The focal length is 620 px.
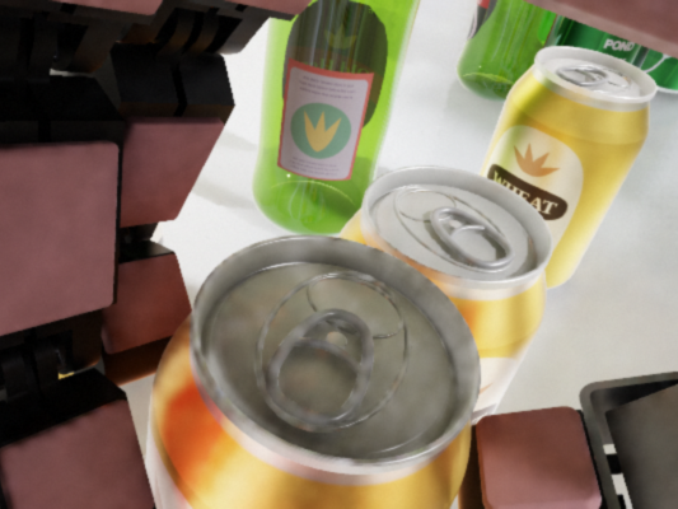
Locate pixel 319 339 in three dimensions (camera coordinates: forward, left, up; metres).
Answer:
(0.118, 0.004, -0.016)

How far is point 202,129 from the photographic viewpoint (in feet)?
0.419

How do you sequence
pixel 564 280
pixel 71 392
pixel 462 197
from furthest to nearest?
pixel 564 280 > pixel 462 197 > pixel 71 392

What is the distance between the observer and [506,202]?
195 mm

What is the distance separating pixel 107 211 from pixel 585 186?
0.242 meters

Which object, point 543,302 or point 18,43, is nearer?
point 18,43

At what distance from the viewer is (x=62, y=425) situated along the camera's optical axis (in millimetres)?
102

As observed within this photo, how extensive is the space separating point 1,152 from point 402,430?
76 mm

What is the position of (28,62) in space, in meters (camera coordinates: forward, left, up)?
(0.093, 0.047, 0.029)

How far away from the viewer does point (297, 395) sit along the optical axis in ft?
0.352

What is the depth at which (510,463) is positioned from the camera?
0.397 feet

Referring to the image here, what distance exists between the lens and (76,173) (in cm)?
9.5

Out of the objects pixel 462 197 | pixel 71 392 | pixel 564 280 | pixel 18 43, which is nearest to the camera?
pixel 18 43

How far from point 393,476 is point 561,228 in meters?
0.231

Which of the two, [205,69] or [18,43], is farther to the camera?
[205,69]

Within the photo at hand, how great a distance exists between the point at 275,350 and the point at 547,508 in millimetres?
56

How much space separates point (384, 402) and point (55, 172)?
66mm

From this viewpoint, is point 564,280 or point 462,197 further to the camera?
point 564,280

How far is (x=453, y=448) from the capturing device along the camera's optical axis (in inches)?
4.41

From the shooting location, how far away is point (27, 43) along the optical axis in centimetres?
9.2

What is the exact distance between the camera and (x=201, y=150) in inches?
5.23

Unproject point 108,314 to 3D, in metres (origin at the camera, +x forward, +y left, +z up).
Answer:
(0.132, 0.049, -0.013)
